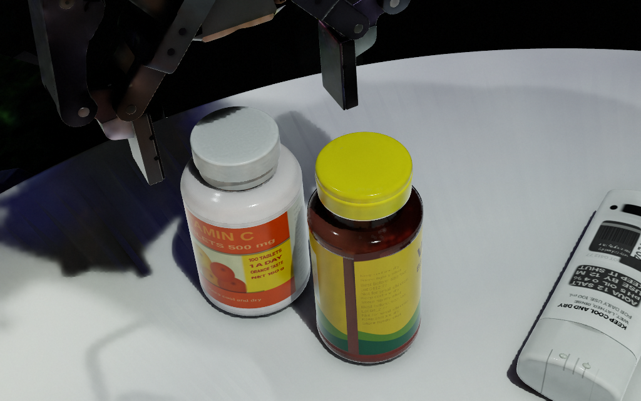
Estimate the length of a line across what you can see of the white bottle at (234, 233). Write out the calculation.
True size ≈ 5.4 cm
Edges: (191, 240), (306, 224)
Size in pixels = √((306 − 191)² + (240 − 224)²) = 116 px
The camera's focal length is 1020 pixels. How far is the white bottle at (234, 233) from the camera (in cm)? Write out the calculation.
Depth = focal length × true size / size in pixels = 1020 × 5.4 / 116 = 47.5 cm
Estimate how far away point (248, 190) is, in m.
0.452
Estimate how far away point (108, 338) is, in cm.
49.6
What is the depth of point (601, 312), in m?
0.452
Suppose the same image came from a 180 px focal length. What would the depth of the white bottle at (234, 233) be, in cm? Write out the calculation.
Depth = focal length × true size / size in pixels = 180 × 5.4 / 116 = 8.4 cm
